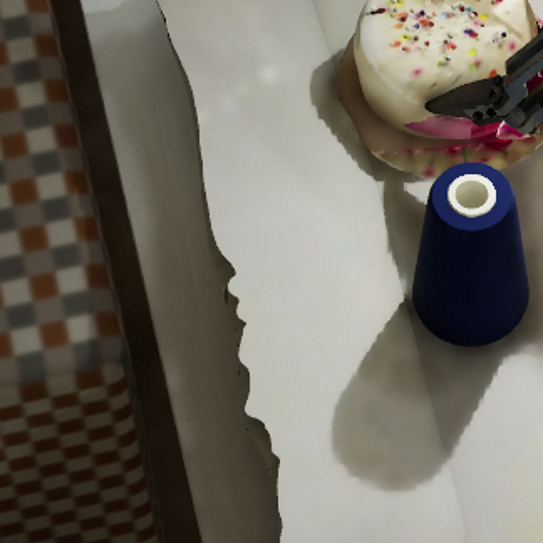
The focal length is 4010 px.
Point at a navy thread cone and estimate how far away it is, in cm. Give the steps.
Pixel: (468, 240)
Opposite edges: (417, 254), (524, 254)
Apparent size = 524 - 417 = 107 px
True size ≈ 5.4 cm
Depth = focal length × true size / apparent size = 4010 × 5.4 / 107 = 202.4 cm
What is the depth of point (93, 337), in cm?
212.1
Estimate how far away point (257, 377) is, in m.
2.024
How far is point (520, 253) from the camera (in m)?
2.028
